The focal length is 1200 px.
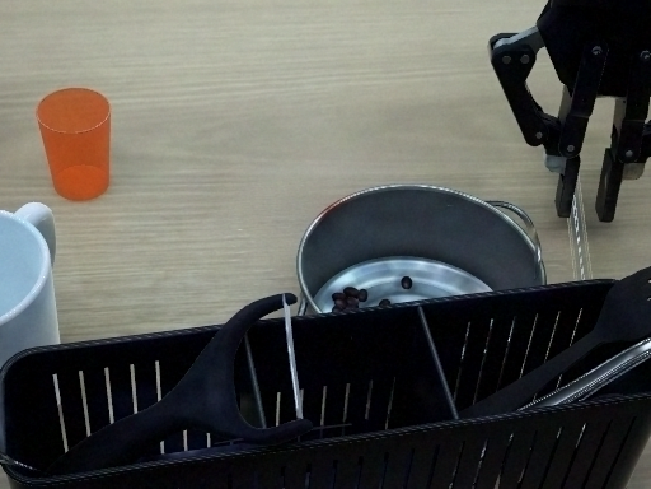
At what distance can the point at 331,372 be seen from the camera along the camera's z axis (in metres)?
0.499

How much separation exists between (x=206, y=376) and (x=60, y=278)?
0.209m

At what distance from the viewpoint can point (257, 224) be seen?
67.1 cm

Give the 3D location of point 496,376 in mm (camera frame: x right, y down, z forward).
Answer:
(75, 58, 526)

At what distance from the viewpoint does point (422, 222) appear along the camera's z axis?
63.6 centimetres

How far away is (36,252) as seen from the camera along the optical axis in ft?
1.750

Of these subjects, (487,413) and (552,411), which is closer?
(552,411)

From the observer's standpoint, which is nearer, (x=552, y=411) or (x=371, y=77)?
(x=552, y=411)

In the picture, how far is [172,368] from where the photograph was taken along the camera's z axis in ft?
1.560

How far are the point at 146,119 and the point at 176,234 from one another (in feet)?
0.341

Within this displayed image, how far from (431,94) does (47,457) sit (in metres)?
0.373

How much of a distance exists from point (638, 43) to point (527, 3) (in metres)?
0.244

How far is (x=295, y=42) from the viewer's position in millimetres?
799

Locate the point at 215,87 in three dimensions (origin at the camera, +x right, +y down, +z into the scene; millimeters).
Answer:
(-70, -99, 760)

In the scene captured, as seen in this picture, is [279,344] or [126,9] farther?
[126,9]

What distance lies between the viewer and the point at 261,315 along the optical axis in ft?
1.501

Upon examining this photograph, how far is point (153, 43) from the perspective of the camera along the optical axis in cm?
78.9
